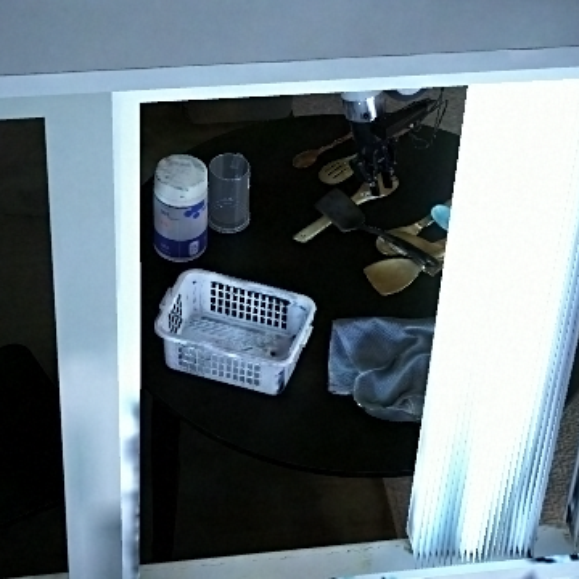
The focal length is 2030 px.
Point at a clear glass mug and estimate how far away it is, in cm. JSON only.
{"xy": [222, 188], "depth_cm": 423.3}
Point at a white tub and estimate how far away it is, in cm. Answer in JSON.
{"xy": [177, 180], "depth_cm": 410.9}
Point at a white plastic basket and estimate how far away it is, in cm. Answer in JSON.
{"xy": [269, 370], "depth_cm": 394.9}
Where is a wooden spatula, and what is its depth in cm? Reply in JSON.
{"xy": [386, 272], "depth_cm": 426.4}
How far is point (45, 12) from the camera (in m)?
2.457
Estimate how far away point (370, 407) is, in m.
3.969
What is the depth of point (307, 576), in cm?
354.1
